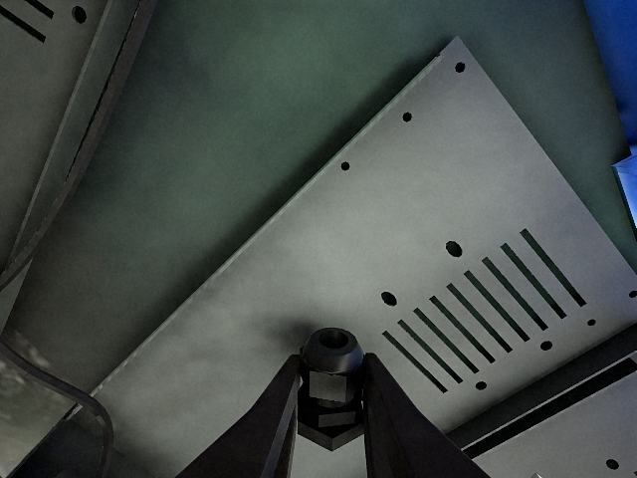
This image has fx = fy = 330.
Compare the black cable gland @ column 320, row 413 with the spot at pixel column 505, row 398: which one is closer to the camera?
The black cable gland @ column 320, row 413.
What's the range from the camera to the spot at pixel column 106, row 168, in centimetres? A rough figure will do. Say it as you would aloud.
Eleven centimetres.
the depth at the spot at pixel column 311, row 283, in centimetres? A rough figure will do. Say it as you would aloud.
Eleven centimetres.
The spot at pixel column 279, row 91 closer than 15 centimetres to the lens? Write 1 for yes and 0 for no.
1
Range to the spot at pixel column 630, row 347, in centimetres? A rough figure will do. Say it as you would aloud.
Eleven centimetres.
Estimate depth: the spot at pixel column 462, row 246. Use centimetres. A rough figure will do. Say it as you would aloud.
Eleven centimetres.
Depth of the spot at pixel column 619, row 65 from the viewer, in centimetres? A rough figure will do. Say it as you would aloud.
Nine centimetres.
So how far is the black cable gland @ column 320, row 413 from the spot at pixel column 311, row 283, in centimetres? A rough figure will do. Say it as you would aloud.
Four centimetres.
